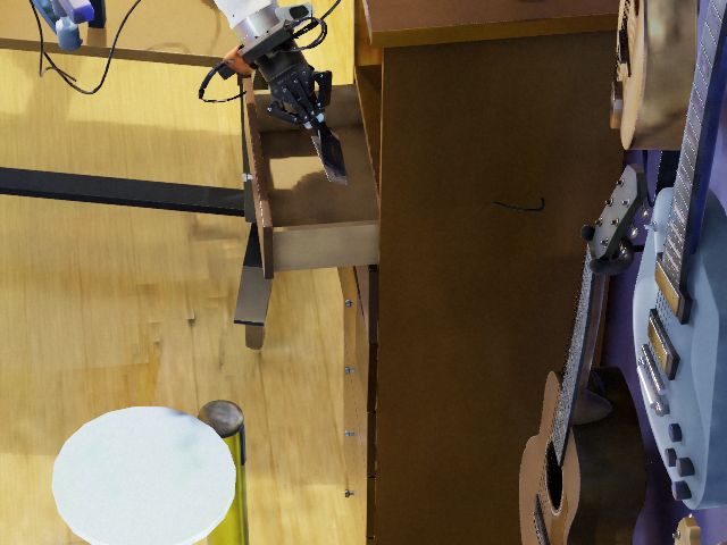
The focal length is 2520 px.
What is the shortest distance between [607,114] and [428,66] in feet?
1.012

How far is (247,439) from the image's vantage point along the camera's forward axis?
16.697 ft

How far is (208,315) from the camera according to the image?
5.325 m

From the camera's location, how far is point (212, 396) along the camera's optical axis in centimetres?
516.8

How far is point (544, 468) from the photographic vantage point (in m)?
3.987

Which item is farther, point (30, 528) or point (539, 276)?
point (30, 528)

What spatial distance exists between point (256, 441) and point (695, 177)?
2.352 meters

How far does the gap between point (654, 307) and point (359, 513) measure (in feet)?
5.450

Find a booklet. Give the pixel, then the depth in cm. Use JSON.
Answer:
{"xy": [332, 161], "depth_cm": 405.5}

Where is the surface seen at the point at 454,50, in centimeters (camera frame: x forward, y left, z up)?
(374.8, -13.6, 33.0)

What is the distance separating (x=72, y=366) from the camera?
17.137 ft

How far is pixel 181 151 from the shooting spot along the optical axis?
566.8 centimetres

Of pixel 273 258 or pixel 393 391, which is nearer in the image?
pixel 273 258

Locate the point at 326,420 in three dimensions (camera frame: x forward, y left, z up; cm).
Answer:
(512.6, 7.5, -30.1)

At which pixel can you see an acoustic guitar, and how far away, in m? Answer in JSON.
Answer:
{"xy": [569, 477], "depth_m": 3.825}

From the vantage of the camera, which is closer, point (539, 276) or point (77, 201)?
point (539, 276)

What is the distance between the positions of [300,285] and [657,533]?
1.498 meters

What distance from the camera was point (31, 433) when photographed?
5.098 m

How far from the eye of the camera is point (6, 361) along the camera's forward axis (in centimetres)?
523.1
